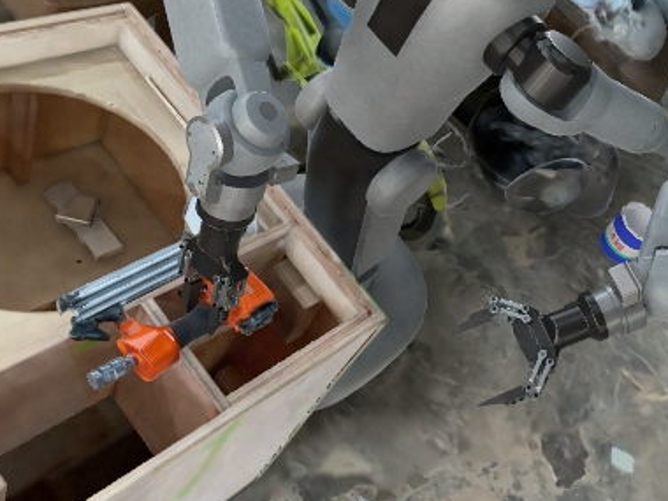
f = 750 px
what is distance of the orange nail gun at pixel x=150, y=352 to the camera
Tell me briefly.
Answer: Maybe 0.95 m.
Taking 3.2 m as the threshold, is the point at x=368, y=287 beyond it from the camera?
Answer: No.
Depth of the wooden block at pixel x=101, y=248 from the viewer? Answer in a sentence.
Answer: The depth is 1.50 m.
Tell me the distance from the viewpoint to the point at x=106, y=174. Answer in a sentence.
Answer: The point at x=106, y=174 sits about 1.62 m away.
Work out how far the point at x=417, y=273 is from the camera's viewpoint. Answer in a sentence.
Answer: I'd estimate 1.94 m.
